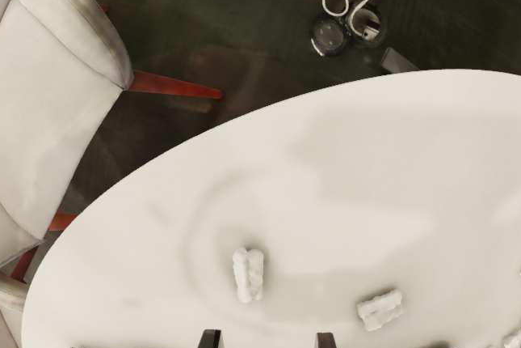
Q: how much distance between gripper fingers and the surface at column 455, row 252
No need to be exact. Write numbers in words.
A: five inches
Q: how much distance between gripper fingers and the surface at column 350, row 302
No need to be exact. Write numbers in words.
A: three inches
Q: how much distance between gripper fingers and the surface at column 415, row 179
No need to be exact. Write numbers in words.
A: four inches
